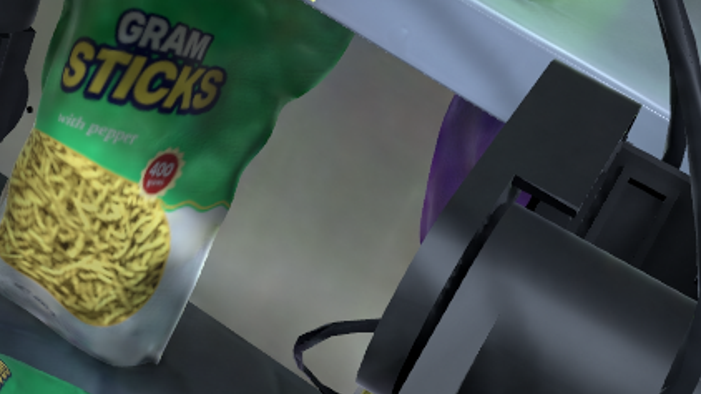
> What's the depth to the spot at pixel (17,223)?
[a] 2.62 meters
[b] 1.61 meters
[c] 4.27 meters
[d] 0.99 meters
[d] 0.99 meters
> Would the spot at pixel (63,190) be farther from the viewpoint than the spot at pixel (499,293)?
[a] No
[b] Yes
[b] Yes
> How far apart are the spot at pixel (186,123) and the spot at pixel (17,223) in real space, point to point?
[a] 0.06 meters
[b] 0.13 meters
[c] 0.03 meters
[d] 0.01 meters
[b] 0.13 meters
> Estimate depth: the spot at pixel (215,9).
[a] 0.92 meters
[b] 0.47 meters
[a] 0.92 meters
